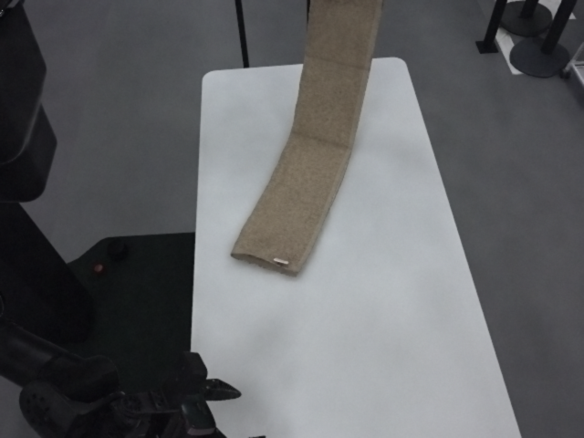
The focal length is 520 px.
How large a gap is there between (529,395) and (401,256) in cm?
95.4

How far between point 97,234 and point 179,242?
0.59m

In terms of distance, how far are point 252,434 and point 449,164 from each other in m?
1.71

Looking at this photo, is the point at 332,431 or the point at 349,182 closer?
the point at 332,431

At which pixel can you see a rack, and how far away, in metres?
(578, 72), 2.518 metres

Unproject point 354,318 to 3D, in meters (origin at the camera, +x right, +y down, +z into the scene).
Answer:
(0.128, 0.203, 1.063)

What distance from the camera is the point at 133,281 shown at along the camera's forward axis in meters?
1.66

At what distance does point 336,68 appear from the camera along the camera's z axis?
126.8 centimetres

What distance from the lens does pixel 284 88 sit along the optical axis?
147.4 centimetres

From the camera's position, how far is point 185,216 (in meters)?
2.19

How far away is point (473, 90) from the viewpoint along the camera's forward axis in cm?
259.9

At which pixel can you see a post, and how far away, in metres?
(531,60), 2.669 metres

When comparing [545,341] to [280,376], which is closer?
[280,376]

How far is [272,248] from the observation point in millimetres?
1148

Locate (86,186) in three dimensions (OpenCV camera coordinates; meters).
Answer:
(-0.917, -0.144, 2.304)

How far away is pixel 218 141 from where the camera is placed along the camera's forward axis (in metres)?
1.36

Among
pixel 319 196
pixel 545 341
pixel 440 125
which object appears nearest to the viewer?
pixel 319 196

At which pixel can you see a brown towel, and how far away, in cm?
(312,164), 129.1 cm

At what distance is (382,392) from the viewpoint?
3.194 ft

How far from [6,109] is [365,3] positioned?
761mm
